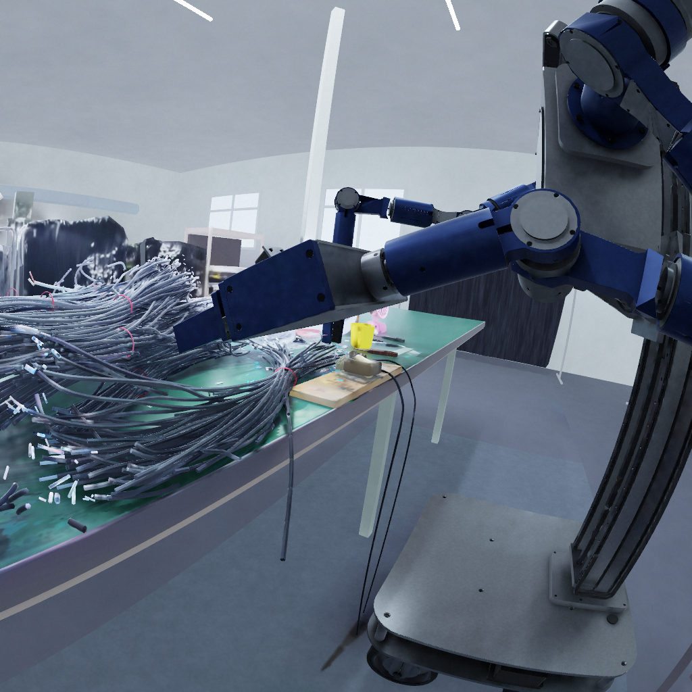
Q1. Where along the depth axis is point column 513, row 672, counting from the camera? A rough figure will do.
A1. 39 centimetres

Q2. Quick one: depth of the yellow tub at column 360, row 331? A rough figure will do.
A2. 85 centimetres

Q3. Which is further into the scene, the loose dark grey cable at column 287, row 519 or point column 230, row 347?
A3. point column 230, row 347

Q4. Given point column 644, row 377 and point column 267, row 274, return the one farther from the camera.
A4. point column 644, row 377

Q5. Estimate the camera's range to point column 353, row 304. A rough figure will do.
A5. 23 centimetres

Q6. is the camera less than 9 centimetres away from point column 579, row 27
A6. no

